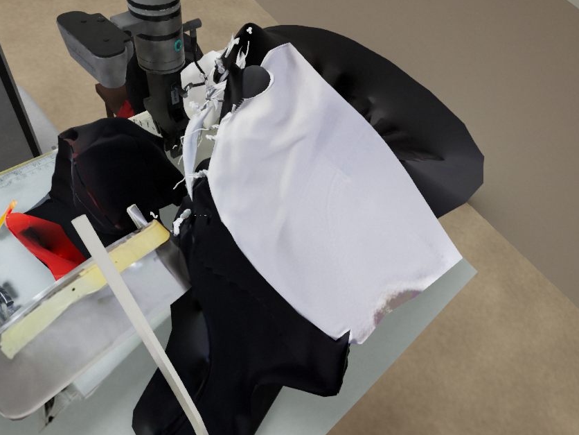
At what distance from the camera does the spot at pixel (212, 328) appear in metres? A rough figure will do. 0.48 meters, roughly.
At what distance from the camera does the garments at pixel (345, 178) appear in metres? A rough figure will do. 0.39 meters, roughly.
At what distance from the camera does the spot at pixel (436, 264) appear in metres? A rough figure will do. 0.41 meters, roughly.
